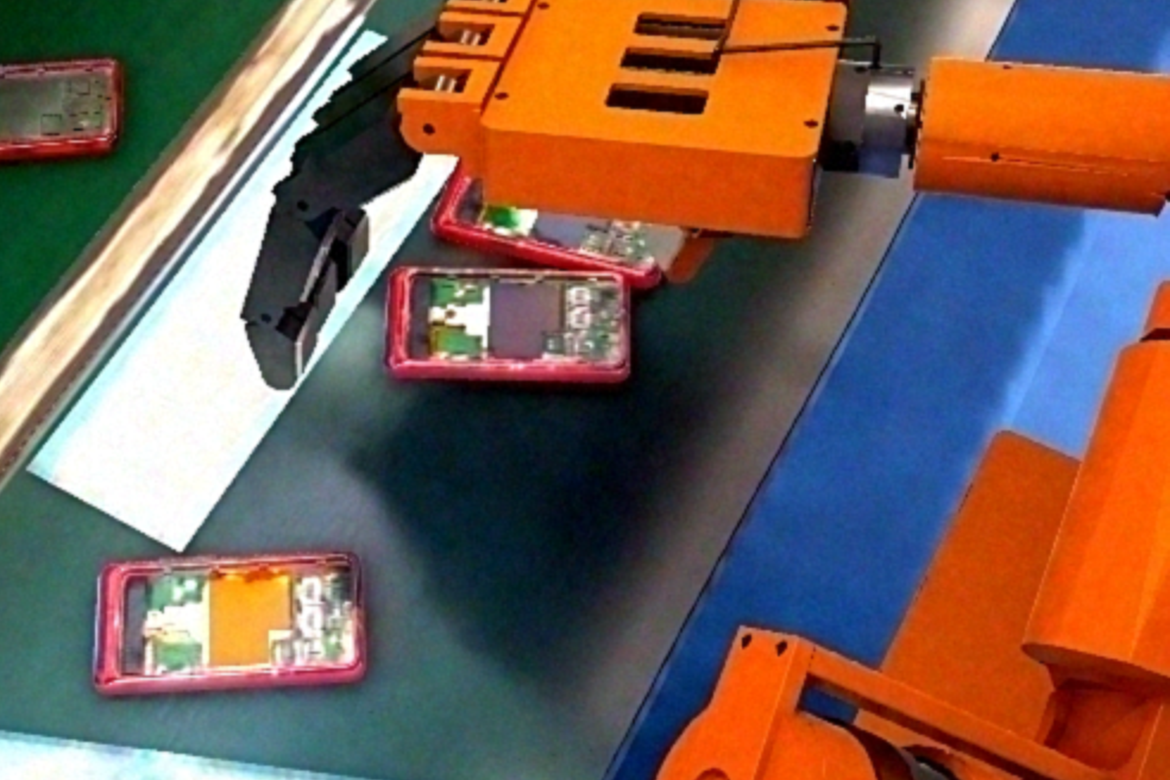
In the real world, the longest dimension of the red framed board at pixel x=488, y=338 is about 123 millimeters.
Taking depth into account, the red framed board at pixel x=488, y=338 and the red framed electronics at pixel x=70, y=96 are 291 millimeters apart.
